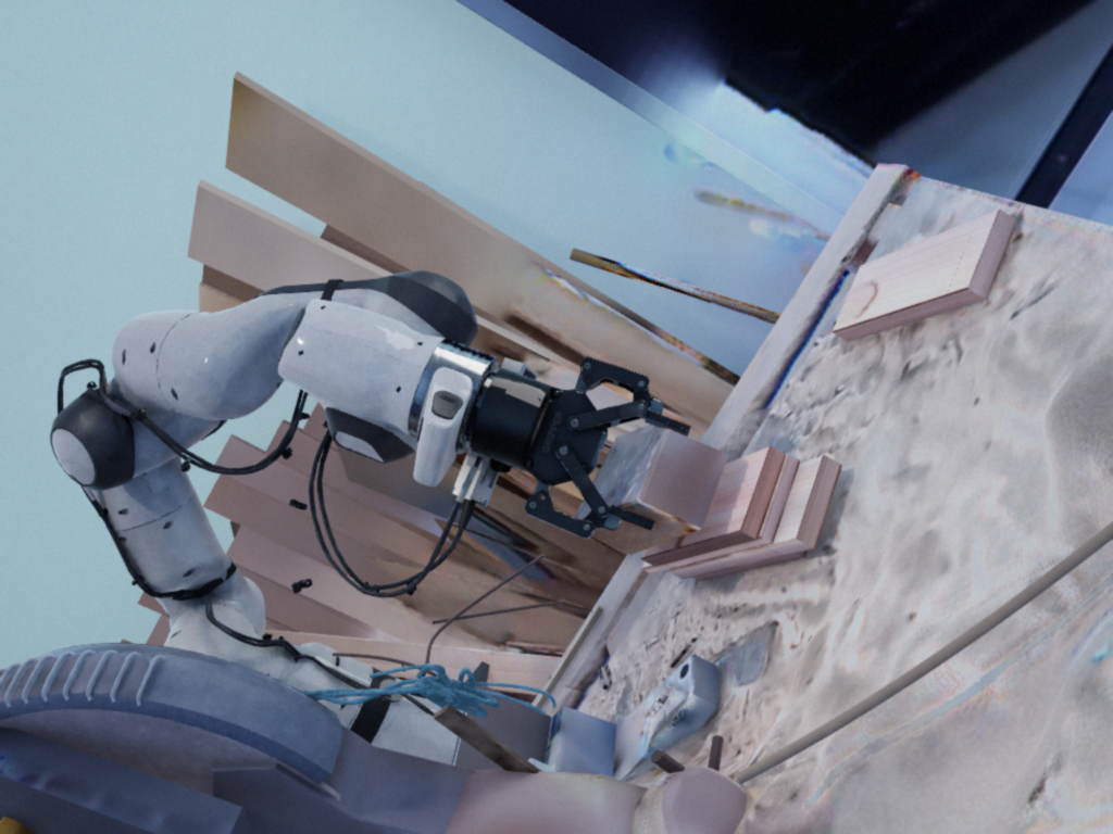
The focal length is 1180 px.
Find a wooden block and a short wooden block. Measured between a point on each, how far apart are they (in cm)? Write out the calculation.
Wooden block: pixel (966, 285), depth ≈ 89.9 cm
Short wooden block: pixel (928, 270), depth ≈ 96.7 cm
Difference in the image plane ≈ 2.1 cm
Depth difference = 96.7 - 89.9 = 6.8 cm
Straight-line distance = √(difference in the image plane² + depth difference²) = √(2.1² + 6.8²) = 7.1 cm
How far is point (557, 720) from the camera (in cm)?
104.4
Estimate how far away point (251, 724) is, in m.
0.72
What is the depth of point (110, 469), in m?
1.25
